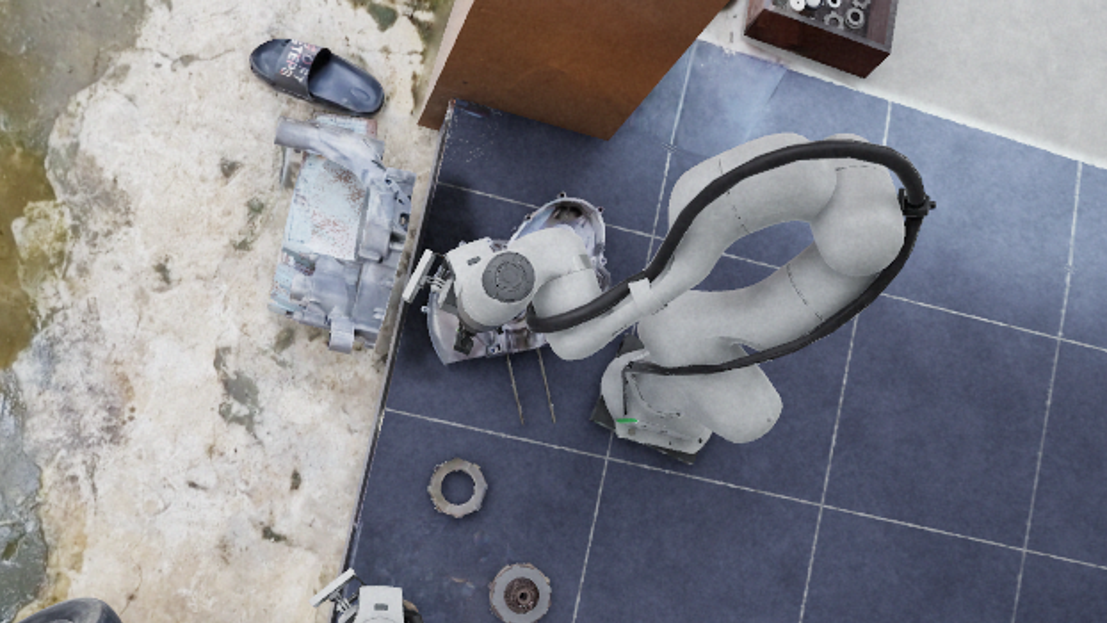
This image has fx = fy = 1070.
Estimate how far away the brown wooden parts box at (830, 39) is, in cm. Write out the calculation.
True size ≈ 24.9 cm
Edge pixels: (756, 39), (893, 39)
Apparent size = 893 - 756 = 137 px
Distance from the camera = focal length · true size / apparent size = 1070 · 24.9 / 137 = 194.5 cm
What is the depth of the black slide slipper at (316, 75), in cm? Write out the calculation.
True size ≈ 26.4 cm
Edge pixels: (251, 54), (384, 98)
Apparent size = √((384 - 251)² + (98 - 54)²) = 140 px
Distance from the camera = focal length · true size / apparent size = 1070 · 26.4 / 140 = 201.8 cm
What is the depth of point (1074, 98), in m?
2.170
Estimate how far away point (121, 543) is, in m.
1.966
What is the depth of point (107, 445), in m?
1.976
